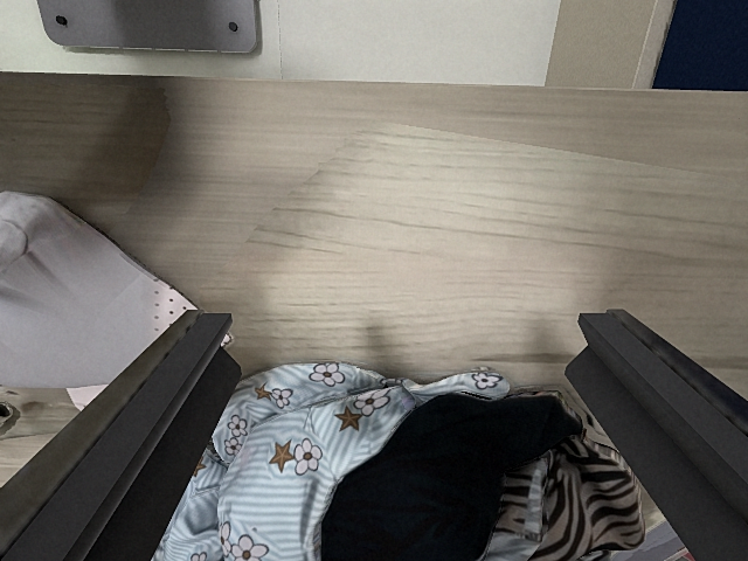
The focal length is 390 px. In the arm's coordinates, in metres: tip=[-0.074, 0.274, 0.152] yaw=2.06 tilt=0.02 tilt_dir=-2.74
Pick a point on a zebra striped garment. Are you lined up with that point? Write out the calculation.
Zebra striped garment: at (526, 492)
Going straight down, the gripper lands at: (387, 218)
Offset right in the picture ≈ 0.090 m
Offset up in the picture ≈ -0.166 m
Picture right, in the arm's axes = (cos(yaw), sin(yaw)) = (cos(2.06), sin(2.06)) = (-0.470, 0.883)
Picture up, in the arm's axes = (-sin(yaw), cos(yaw)) = (-0.883, -0.470)
Move = offset right × picture right + offset up × picture up = 0.090 × (-0.470, 0.883) + (-0.166) × (-0.883, -0.470) = (0.104, 0.157) m
New position = tip + move = (-0.074, 0.274) + (0.104, 0.157) = (0.030, 0.431) m
Length of the move = √(0.104² + 0.157²) = 0.188 m
Lined up (within 0.02 m)? 0.188 ≥ 0.02, so no
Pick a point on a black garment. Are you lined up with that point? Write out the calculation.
Black garment: at (402, 517)
Going straight down, the gripper lands at: (387, 218)
Offset right in the picture ≈ 0.008 m
Offset up in the picture ≈ -0.163 m
Picture right, in the arm's axes = (cos(yaw), sin(yaw)) = (cos(2.06), sin(2.06)) = (-0.470, 0.883)
Picture up, in the arm's axes = (-sin(yaw), cos(yaw)) = (-0.883, -0.470)
Move = offset right × picture right + offset up × picture up = 0.008 × (-0.470, 0.883) + (-0.163) × (-0.883, -0.470) = (0.140, 0.084) m
New position = tip + move = (-0.074, 0.274) + (0.140, 0.084) = (0.066, 0.358) m
Length of the move = √(0.140² + 0.084²) = 0.163 m
Lined up (within 0.02 m)? 0.163 ≥ 0.02, so no
